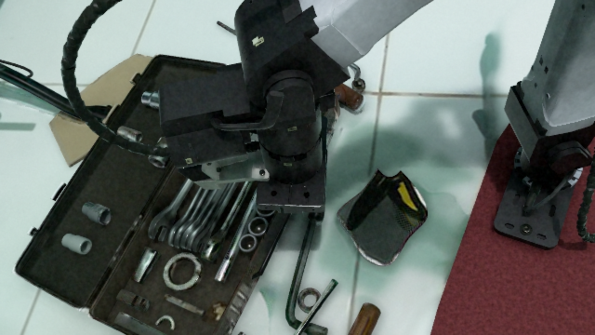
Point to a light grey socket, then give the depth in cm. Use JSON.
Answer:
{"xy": [71, 241], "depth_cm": 70.0}

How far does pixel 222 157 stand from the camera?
43.4 cm

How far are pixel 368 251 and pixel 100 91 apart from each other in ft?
1.733

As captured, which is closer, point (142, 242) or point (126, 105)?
point (142, 242)

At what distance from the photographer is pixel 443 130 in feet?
2.342

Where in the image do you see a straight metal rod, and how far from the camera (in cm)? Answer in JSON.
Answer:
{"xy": [315, 309], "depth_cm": 61.8}

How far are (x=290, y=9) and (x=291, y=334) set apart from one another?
1.359 feet

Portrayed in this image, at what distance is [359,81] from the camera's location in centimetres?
76.7

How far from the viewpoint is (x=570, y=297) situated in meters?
0.575

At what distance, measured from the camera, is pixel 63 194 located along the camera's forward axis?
2.469 ft

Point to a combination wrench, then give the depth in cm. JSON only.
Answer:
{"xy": [213, 221], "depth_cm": 69.8}

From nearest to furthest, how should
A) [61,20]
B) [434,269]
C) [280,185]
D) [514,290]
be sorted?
[280,185] < [514,290] < [434,269] < [61,20]

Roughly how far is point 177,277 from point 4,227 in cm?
30.7

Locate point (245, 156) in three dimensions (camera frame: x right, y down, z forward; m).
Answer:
(-0.050, -0.010, 0.516)

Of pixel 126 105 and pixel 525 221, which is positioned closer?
pixel 525 221

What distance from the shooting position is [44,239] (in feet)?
2.427

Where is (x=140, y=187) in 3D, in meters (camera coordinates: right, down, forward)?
(-0.219, 0.028, 0.741)

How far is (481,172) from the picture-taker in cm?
67.4

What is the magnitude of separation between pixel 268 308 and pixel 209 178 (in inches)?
8.12

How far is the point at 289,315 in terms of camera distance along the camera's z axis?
0.627 m

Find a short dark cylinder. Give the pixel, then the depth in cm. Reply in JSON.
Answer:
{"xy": [124, 297], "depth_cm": 67.7}

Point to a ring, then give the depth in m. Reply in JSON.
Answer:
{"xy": [198, 278], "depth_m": 0.673}
